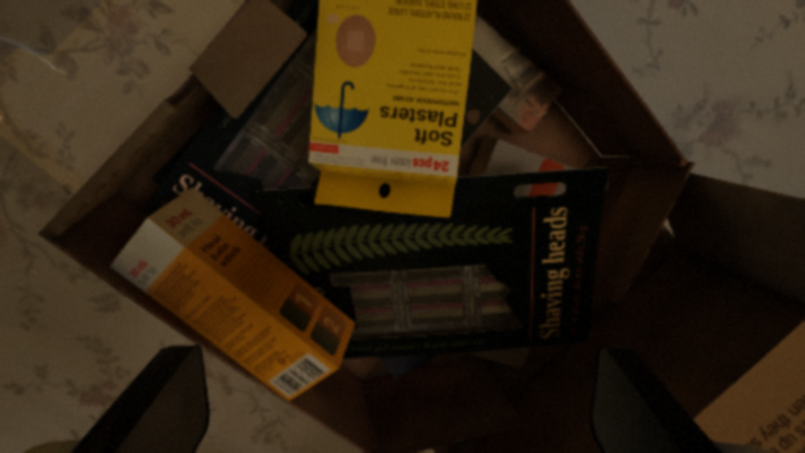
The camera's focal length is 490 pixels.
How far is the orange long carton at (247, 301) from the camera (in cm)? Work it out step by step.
Physical size ≈ 13.3 cm
Edges: (144, 221), (336, 371)
Size in the image = √((336 − 144)² + (371 − 221)²) = 244 px
Distance = focal length × physical size / size in the image = 490 × 13.3 / 244 = 26.7 cm
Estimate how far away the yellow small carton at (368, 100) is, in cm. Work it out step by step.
Physical size ≈ 7.9 cm
Edges: (313, 95), (465, 109)
Size in the image = √((465 − 313)² + (109 − 95)²) = 153 px
Distance = focal length × physical size / size in the image = 490 × 7.9 / 153 = 25.3 cm
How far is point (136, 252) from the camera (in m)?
0.265
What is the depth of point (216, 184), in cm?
29.9
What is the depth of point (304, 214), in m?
0.292
